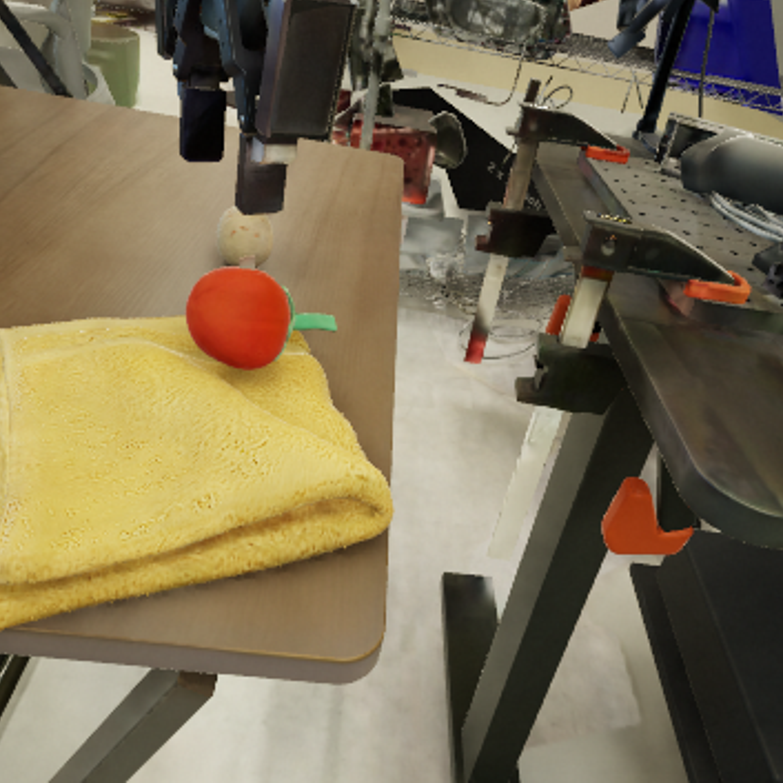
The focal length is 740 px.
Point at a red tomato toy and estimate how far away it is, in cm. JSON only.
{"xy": [238, 298], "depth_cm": 35.6}
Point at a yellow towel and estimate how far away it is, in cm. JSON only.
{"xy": [60, 418], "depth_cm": 32.8}
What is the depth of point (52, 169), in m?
0.60
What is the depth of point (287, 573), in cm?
30.1
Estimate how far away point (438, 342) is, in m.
1.92
